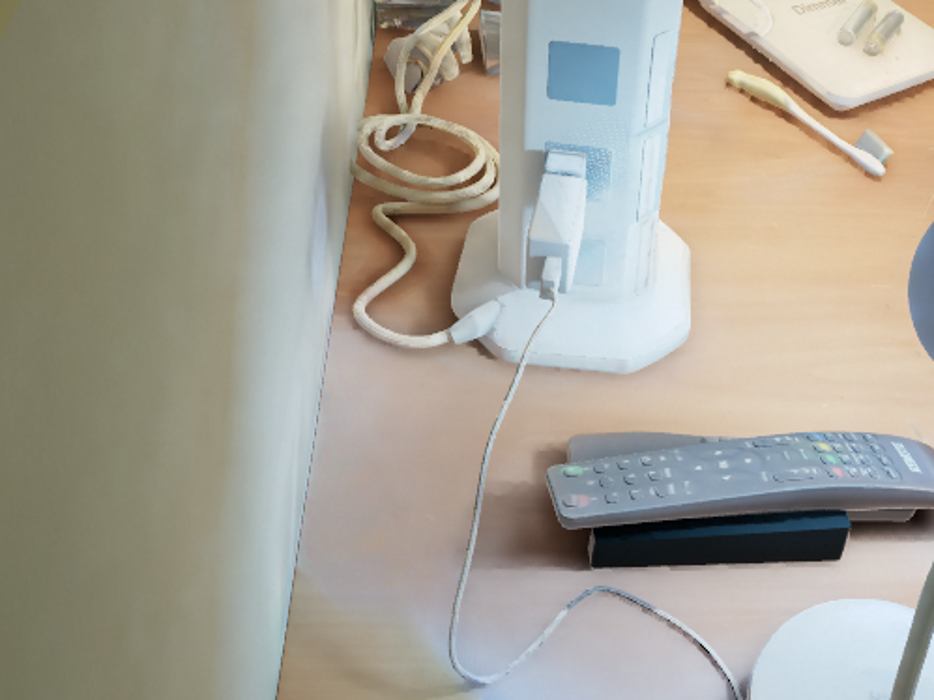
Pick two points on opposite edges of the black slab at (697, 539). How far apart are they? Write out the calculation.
Actual size: about 12.8 cm
Endpoints: (589, 543), (847, 534)
Apparent size = sqrt((847 - 589)^2 + (543 - 534)^2) = 258 px
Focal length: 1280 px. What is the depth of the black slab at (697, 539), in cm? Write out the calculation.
Depth = focal length * actual size / apparent size = 1280 * 12.8 / 258 = 63.5 cm
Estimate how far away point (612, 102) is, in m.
0.639
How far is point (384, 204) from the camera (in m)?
0.828
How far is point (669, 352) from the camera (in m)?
0.749
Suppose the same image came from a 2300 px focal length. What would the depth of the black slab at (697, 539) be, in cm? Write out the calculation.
Depth = focal length * actual size / apparent size = 2300 * 12.8 / 258 = 114.1 cm
